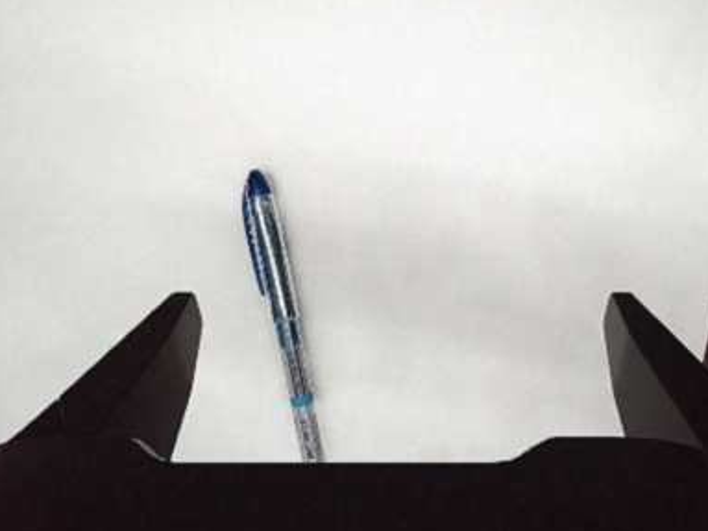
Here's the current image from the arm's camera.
Please verify whether the lens is less than 64 centimeters from the pen cap @ [267, 261]. Yes.
From the camera's point of view, is pixel [610, 256] more than 10 centimeters away? Yes.
depth from camera for pixel [15, 24]
Measure in centimetres. Digits only. 29.7
How far back from the lens is pixel [56, 271]? Measure in centimetres. Digits only. 31.3
Need depth of pixel [575, 126] from the camera. Measure in centimetres. Digits only. 27.3
